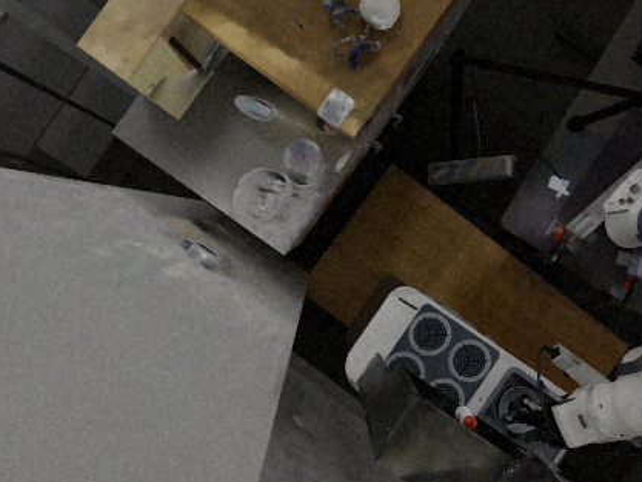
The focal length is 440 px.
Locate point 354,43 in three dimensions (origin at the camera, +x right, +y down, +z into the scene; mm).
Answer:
(54, -312, 690)

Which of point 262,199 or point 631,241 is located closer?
point 262,199

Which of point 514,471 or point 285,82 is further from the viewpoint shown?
point 514,471

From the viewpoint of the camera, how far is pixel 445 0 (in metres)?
0.687

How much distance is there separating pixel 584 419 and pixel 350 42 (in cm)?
70.4

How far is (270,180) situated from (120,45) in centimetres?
33.6

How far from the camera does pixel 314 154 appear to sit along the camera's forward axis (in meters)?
0.780

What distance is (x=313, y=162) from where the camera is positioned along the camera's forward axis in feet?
2.563

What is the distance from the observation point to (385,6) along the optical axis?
647mm

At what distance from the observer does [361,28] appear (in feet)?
2.260

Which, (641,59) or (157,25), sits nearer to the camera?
(157,25)

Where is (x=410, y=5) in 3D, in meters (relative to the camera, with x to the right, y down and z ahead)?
(0.142, -0.375, 0.687)

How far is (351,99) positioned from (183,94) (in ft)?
1.343

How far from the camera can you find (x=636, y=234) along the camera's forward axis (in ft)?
3.630

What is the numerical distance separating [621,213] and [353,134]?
873 mm

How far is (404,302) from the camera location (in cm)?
118.1

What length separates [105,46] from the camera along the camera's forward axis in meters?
0.703

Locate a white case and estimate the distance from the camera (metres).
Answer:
(328, 110), 0.671 metres
